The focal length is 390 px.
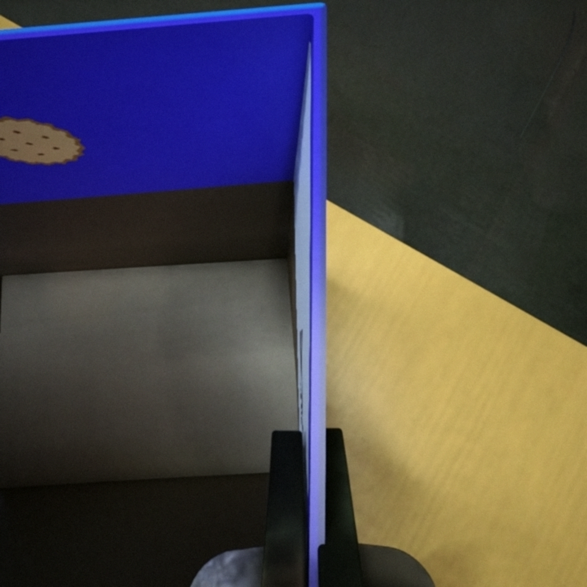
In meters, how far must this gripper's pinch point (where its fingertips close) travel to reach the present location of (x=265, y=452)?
0.206

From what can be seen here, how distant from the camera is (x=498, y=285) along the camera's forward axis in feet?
3.533

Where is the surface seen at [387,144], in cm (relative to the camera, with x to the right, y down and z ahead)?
(27.3, -43.4, 113.4)

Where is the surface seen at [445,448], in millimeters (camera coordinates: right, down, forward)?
(115, 118, 295)

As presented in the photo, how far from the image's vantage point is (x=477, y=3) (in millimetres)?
1204

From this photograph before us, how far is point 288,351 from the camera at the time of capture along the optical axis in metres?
0.297

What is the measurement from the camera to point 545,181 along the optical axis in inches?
44.17

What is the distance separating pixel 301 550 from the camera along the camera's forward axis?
0.217ft

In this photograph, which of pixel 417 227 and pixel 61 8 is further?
pixel 61 8

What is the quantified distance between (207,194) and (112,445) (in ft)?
0.714

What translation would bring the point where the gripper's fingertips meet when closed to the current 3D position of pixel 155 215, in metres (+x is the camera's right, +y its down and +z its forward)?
(-0.071, -0.080, 0.096)

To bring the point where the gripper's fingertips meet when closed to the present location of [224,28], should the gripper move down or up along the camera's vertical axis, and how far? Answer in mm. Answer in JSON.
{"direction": "up", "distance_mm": 99}

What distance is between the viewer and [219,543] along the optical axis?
0.587 ft

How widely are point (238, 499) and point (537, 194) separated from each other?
121.8 cm

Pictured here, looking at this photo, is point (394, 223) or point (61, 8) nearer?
point (394, 223)

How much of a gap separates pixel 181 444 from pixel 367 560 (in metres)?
0.250

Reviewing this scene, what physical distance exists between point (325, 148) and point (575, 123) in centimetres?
143.5

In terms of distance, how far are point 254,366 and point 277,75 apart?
227 millimetres

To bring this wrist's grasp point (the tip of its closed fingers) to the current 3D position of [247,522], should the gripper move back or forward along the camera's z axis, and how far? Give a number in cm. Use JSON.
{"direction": "forward", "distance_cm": 10.4}

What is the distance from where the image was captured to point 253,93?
106 mm

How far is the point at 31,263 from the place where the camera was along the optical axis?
0.270 meters

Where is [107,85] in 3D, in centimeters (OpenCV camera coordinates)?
(-4.7, -5.2, 9.7)

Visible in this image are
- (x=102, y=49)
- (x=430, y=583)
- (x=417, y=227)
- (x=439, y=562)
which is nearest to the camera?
(x=430, y=583)

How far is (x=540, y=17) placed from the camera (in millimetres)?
1199

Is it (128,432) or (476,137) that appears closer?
(128,432)

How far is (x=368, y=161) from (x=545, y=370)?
0.934 metres

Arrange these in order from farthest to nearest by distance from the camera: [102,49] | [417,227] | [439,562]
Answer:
[417,227] > [439,562] > [102,49]
